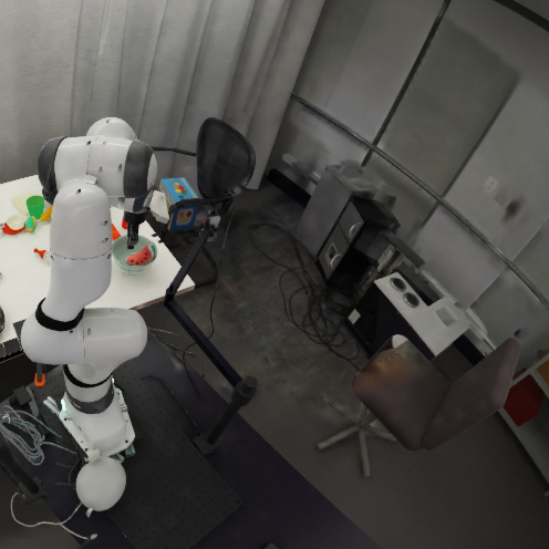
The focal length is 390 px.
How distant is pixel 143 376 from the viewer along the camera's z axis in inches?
41.77

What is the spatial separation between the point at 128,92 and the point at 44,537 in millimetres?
2242

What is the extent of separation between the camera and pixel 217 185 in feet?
7.586

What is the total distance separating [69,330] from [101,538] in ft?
1.799

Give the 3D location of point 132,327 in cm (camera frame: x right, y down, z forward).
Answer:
(-26.7, 9.6, 68.5)

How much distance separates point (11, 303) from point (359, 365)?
206.5 cm

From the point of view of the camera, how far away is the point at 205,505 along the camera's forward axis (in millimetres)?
854

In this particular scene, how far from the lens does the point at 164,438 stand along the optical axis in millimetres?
942

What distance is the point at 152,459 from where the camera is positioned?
2.915ft

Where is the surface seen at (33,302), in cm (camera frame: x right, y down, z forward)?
(-78.4, 7.5, 108.8)

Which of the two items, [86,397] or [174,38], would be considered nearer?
[86,397]

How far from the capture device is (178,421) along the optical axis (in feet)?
3.303

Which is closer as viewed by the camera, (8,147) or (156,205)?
(156,205)

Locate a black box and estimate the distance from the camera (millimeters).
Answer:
(366, 221), 2456 millimeters

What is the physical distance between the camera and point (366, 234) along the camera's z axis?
2.541 meters

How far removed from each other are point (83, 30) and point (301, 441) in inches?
92.44

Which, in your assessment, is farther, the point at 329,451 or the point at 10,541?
the point at 329,451

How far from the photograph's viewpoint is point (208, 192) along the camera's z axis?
238.9 centimetres

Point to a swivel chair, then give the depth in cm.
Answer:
[414, 401], 162.4 cm
